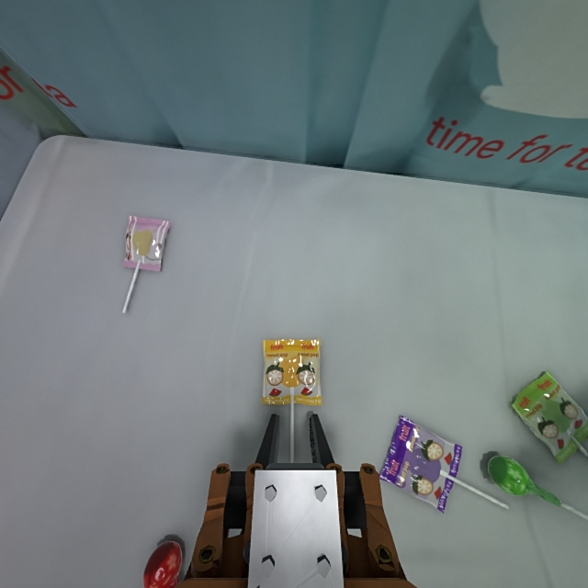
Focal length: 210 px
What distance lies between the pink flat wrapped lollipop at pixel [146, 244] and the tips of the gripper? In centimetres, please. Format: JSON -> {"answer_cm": 24.1}
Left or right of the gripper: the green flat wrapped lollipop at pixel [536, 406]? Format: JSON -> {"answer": "right"}
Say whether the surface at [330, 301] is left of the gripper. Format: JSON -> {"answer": false}
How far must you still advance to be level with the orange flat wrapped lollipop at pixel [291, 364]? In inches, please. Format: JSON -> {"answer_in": 0.6}
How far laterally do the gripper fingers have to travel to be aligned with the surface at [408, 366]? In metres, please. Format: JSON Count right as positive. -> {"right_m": 0.114}
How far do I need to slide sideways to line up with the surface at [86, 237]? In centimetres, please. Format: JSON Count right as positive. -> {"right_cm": -23.6}
